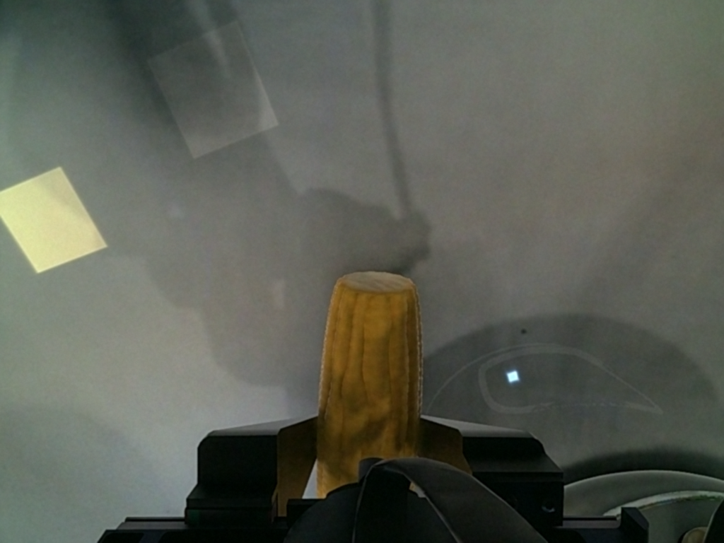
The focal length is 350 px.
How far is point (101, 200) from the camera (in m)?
0.191
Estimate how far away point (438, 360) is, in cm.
21.9
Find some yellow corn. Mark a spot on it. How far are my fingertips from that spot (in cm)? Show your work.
Where the fingertips would meet: pixel (367, 417), depth ≈ 20.2 cm
Yellow corn: pixel (364, 387), depth ≈ 15.2 cm
Ahead = object depth − fingertip depth = 15.2 − 20.2 = -5.0 cm
Right of the fingertips ≈ -0.2 cm
Down from the fingertips ≈ -3.4 cm
Total distance = √(ahead² + right² + down²) = √((-5.0)² + (-0.2)² + (-3.4)²) = 6.0 cm
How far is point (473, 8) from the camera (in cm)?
16.3
